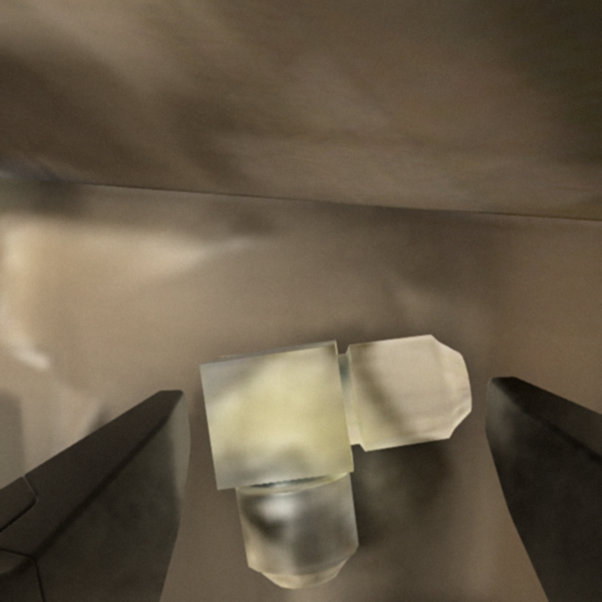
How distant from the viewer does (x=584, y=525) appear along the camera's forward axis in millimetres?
79

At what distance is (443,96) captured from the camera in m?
0.061

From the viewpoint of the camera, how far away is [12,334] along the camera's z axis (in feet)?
0.402

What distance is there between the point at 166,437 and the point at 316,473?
0.91 inches

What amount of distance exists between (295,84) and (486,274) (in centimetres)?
6.7

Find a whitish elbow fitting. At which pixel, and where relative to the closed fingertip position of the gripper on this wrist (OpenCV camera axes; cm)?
(304, 420), offset (-0.6, -0.1, -1.0)

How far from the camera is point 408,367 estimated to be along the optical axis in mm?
103

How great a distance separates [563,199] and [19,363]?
0.316ft

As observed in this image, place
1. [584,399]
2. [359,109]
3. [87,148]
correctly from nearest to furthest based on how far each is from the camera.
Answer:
[359,109]
[87,148]
[584,399]

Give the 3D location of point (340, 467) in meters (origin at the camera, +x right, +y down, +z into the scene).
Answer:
(0.006, 0.025, 0.101)

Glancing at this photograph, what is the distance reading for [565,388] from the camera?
0.385ft

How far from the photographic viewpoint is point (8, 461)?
0.123 m

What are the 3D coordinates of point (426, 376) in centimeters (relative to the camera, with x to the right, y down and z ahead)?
(1.9, 1.1, 10.2)

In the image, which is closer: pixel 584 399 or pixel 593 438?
pixel 593 438

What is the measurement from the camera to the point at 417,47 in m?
0.051

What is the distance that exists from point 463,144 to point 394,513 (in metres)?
0.070

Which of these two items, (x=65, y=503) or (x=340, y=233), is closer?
(x=65, y=503)

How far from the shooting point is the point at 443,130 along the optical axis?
0.230 feet
